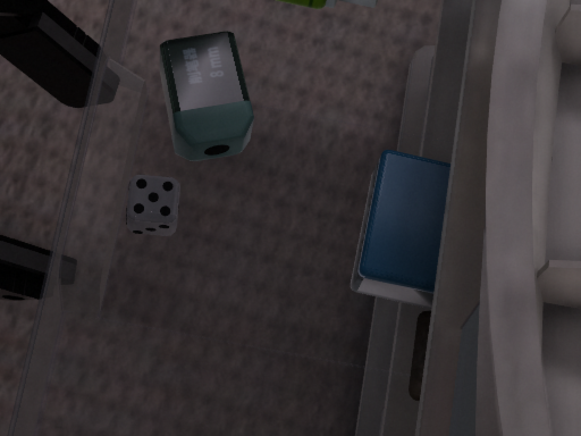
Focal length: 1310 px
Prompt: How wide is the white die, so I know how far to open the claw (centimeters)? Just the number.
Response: 1.5

